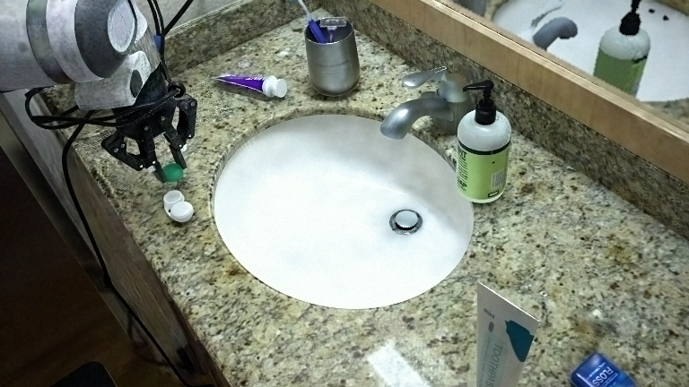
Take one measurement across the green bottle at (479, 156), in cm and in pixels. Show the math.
Physical span ≈ 6.6 cm
Opposite edges: (456, 155), (508, 158)
Apparent span = √((508 − 456)² + (158 − 155)²) = 52 px
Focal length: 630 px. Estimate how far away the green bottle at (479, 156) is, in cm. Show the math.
Distance = focal length × physical span ÷ apparent span = 630 × 6.6 ÷ 52 = 80.0 cm
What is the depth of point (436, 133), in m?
0.971
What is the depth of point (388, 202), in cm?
109.2
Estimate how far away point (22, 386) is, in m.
1.766
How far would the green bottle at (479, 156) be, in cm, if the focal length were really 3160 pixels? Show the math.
Distance = focal length × physical span ÷ apparent span = 3160 × 6.6 ÷ 52 = 401.1 cm
